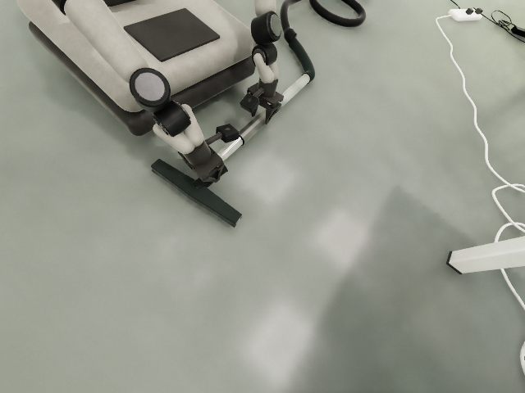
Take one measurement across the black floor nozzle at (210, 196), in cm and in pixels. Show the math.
Real span ≈ 27.5 cm
Edges: (155, 161), (241, 216)
Span in the image = √((241 − 155)² + (216 − 161)²) = 102 px
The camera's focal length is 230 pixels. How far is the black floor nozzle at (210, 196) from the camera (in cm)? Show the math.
Distance from the camera = focal length × real span ÷ span in the image = 230 × 27.5 ÷ 102 = 62.0 cm
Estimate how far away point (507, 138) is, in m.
1.08
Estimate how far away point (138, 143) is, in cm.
67.6
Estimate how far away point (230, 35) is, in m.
0.66
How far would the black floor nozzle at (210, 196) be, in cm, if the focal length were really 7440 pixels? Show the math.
Distance from the camera = focal length × real span ÷ span in the image = 7440 × 27.5 ÷ 102 = 2005.9 cm
